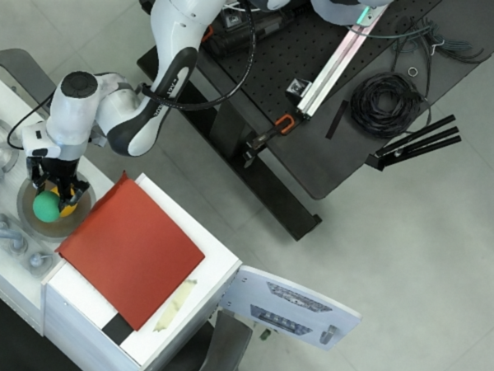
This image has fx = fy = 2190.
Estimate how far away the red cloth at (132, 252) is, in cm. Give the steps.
Real size ≈ 22.4 cm
Opposite edges: (89, 211), (173, 292)
Apparent size = √((173 − 89)² + (292 − 211)²) = 117 px
Depth = focal length × real size ÷ apparent size = 2190 × 22.4 ÷ 117 = 419.3 cm
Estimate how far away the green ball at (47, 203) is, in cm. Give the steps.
Real size ≈ 6.4 cm
Opposite edges: (47, 190), (47, 221)
Apparent size = 221 − 190 = 31 px
Depth = focal length × real size ÷ apparent size = 2190 × 6.4 ÷ 31 = 452.1 cm
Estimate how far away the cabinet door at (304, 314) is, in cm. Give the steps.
Real size ≈ 25.4 cm
Opposite edges: (230, 283), (348, 333)
Apparent size = √((348 − 230)² + (333 − 283)²) = 128 px
Depth = focal length × real size ÷ apparent size = 2190 × 25.4 ÷ 128 = 434.6 cm
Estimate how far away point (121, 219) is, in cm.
414.9
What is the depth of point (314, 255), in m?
5.460
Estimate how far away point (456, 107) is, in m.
5.541
